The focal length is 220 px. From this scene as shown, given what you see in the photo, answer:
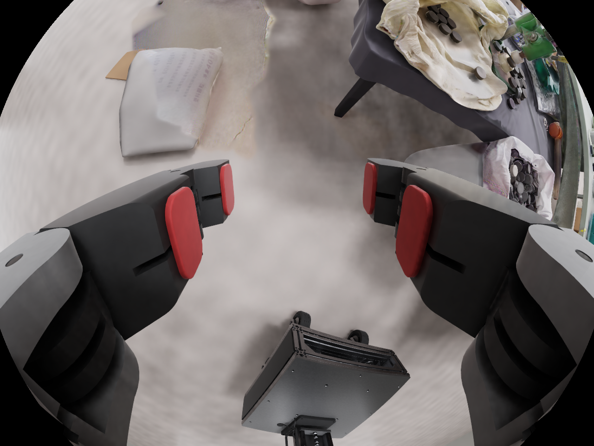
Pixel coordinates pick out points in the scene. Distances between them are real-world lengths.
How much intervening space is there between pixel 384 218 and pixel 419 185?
0.060m

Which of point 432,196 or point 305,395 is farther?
point 305,395

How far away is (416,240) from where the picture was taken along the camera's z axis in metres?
0.070

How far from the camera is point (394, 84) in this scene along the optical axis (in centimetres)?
40.0

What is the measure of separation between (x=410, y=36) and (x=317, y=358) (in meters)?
0.844

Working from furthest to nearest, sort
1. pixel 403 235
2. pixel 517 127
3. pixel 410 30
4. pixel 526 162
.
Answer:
pixel 526 162
pixel 517 127
pixel 410 30
pixel 403 235

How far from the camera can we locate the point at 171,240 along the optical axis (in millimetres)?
65

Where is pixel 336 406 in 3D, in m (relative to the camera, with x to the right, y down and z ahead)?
(0.151, 0.705, 0.616)

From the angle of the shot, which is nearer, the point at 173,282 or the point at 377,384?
the point at 173,282

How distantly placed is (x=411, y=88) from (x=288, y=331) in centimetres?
81.6

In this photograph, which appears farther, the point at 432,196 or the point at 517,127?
the point at 517,127

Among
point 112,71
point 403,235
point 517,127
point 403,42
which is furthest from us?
point 112,71

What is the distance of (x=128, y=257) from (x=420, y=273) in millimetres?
97

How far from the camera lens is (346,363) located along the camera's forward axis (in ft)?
2.010

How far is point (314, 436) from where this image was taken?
0.552m

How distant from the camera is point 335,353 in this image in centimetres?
76.6

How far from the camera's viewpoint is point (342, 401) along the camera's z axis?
612 millimetres

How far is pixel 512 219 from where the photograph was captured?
0.036m

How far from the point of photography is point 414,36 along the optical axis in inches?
10.04

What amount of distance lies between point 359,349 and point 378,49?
36.85 inches

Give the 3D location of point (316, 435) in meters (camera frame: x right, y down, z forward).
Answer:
(0.075, 0.824, 0.554)

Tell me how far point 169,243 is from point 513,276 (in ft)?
0.339

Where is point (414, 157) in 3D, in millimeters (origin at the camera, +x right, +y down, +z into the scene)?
(486, -273, 784)
